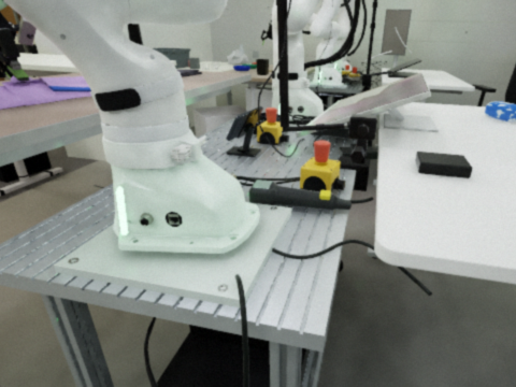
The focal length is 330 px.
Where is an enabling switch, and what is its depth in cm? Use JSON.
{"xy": [316, 198], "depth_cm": 60.6}
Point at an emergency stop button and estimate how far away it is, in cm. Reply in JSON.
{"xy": [323, 178], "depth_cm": 66.6}
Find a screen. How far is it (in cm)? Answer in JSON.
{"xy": [425, 125], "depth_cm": 104.4}
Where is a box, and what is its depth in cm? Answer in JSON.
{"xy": [456, 170], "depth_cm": 66.2}
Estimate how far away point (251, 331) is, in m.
0.38
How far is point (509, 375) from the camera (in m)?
1.11
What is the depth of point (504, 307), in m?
1.40
